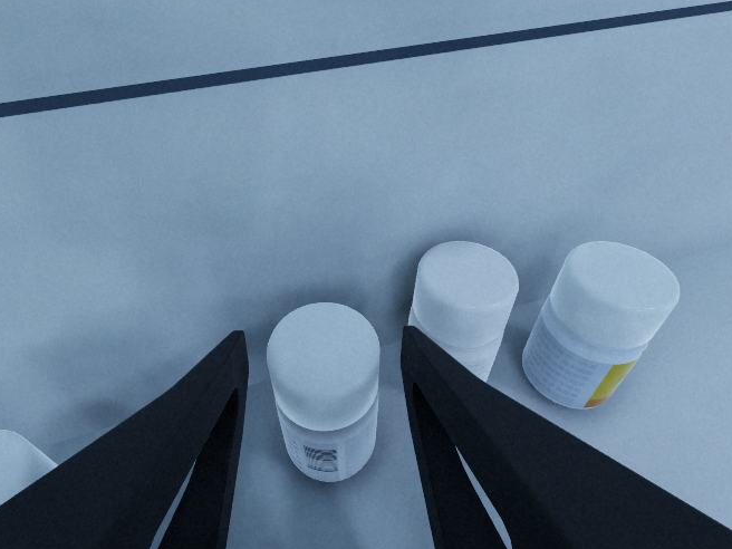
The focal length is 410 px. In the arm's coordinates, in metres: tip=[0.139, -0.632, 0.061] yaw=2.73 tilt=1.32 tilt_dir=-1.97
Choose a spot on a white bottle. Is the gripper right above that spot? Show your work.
White bottle: pixel (558, 366)
Spot straight below the gripper: (325, 361)
Offset right in the picture ≈ 0.075 m
Offset up in the picture ≈ 0.005 m
Picture right, in the arm's axes = (cos(yaw), sin(yaw)) = (cos(2.73), sin(2.73)) = (-0.916, 0.400)
Picture up, in the arm's axes = (-sin(yaw), cos(yaw)) = (-0.400, -0.916)
Move = offset right × picture right + offset up × picture up = 0.075 × (-0.916, 0.400) + 0.005 × (-0.400, -0.916) = (-0.071, 0.025) m
Target = tip + move = (0.139, -0.632) + (-0.071, 0.025) = (0.068, -0.607) m
Length of the move = √((-0.071)² + 0.025²) = 0.075 m
Lined up (within 0.02 m)? 0.075 ≥ 0.02, so no
